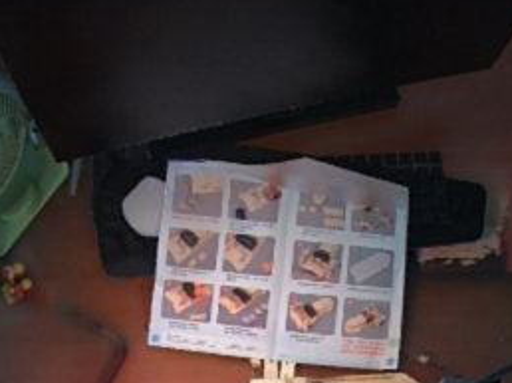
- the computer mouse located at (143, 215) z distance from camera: 72.7 cm
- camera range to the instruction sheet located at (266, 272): 71.7 cm
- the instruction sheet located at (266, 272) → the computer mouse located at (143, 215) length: 15.2 cm
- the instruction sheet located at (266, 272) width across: 28.2 cm
